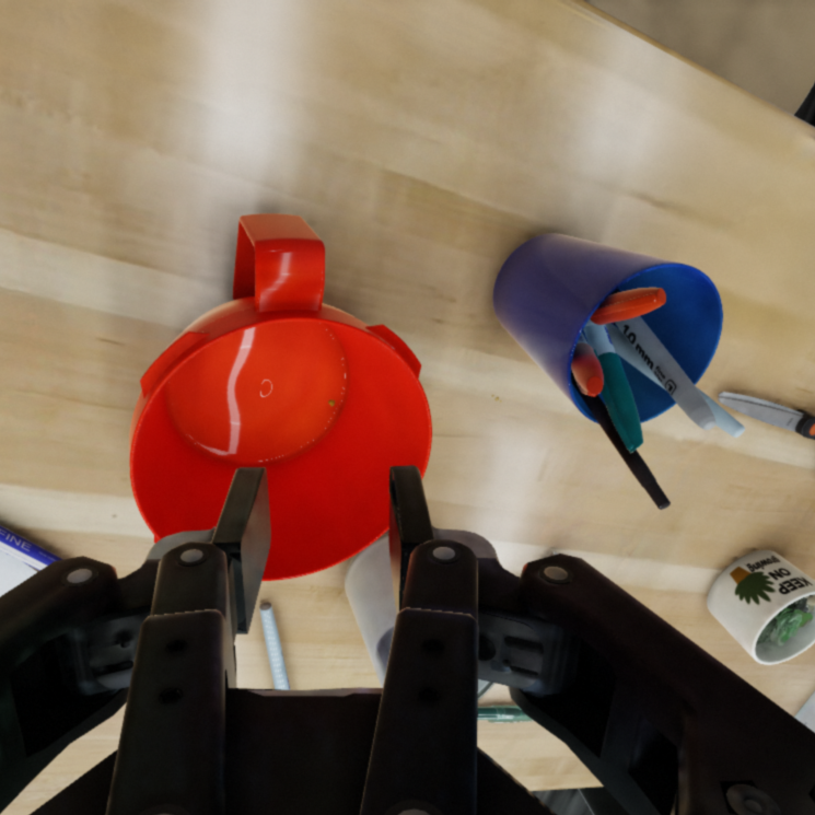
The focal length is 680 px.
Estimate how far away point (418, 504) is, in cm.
14.3
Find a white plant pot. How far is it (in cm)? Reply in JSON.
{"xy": [802, 612], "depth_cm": 55.8}
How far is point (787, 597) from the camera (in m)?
0.531
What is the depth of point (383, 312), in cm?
37.2
